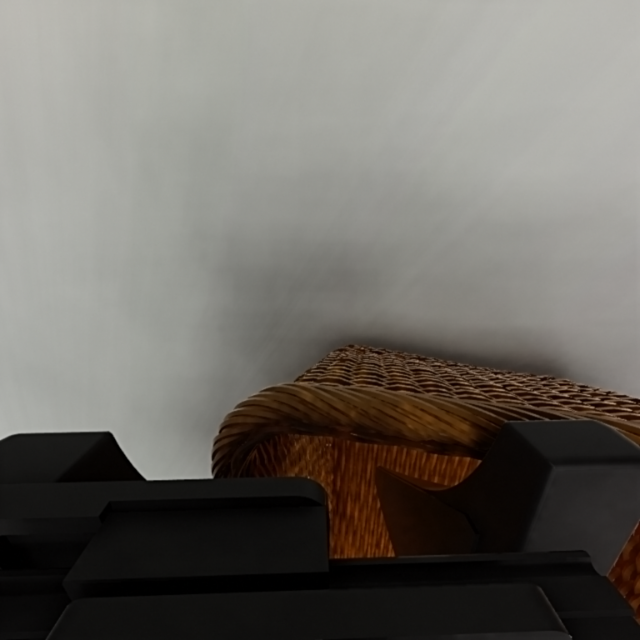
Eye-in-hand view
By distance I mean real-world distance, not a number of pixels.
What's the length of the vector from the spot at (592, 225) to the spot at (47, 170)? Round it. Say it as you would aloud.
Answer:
Thirty-one centimetres
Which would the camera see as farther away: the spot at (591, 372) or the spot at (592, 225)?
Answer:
The spot at (591, 372)
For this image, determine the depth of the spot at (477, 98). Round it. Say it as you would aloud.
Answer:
Eleven centimetres
